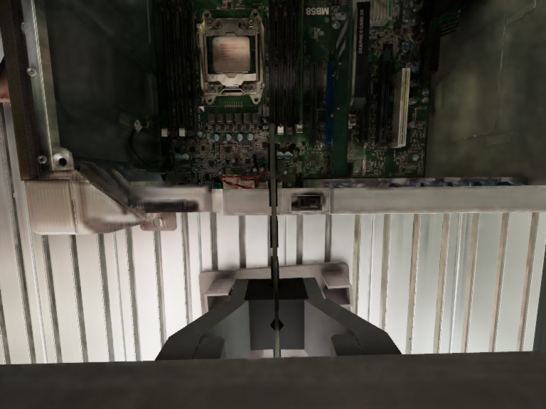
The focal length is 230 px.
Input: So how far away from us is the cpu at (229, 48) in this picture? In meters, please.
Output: 0.259 meters
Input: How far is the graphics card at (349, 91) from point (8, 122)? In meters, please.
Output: 0.431 meters
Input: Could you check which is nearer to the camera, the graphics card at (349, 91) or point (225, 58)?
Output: the graphics card at (349, 91)
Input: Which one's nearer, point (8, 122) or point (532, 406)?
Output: point (532, 406)
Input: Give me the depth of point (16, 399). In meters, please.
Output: 0.032 meters
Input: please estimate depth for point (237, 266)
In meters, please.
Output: 0.318 meters
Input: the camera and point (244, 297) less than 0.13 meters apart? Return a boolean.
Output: true
